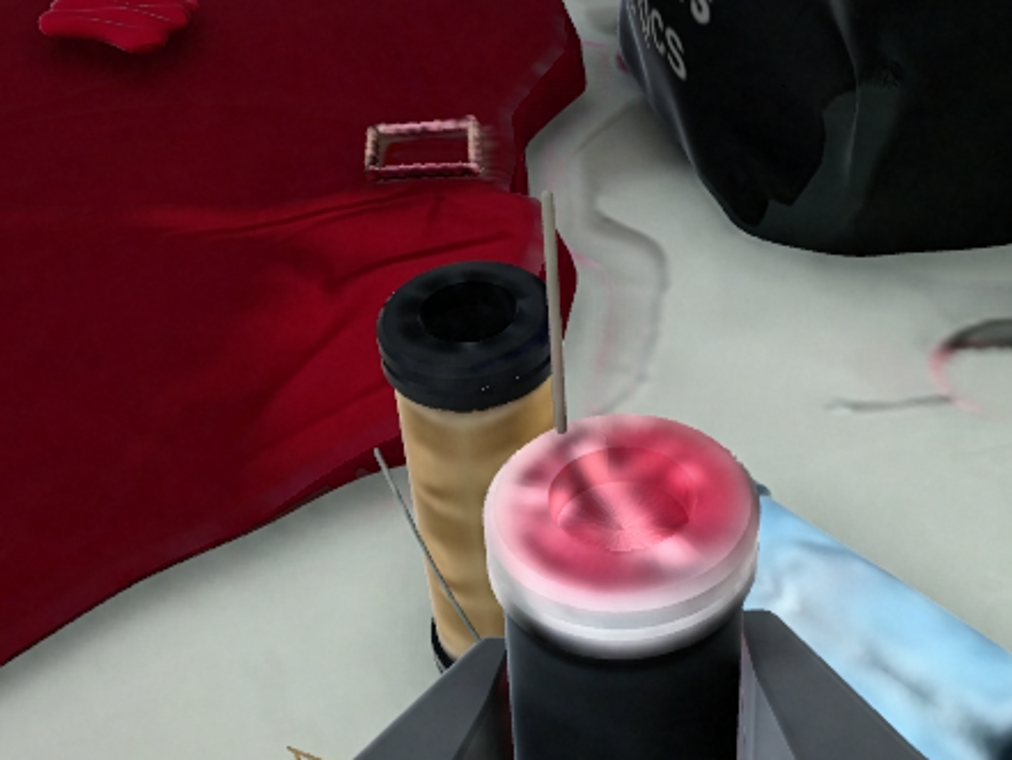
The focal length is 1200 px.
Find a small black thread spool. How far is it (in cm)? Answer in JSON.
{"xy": [627, 756], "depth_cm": 8.5}
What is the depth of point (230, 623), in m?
0.164
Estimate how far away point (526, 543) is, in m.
0.080
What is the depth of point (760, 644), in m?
0.087
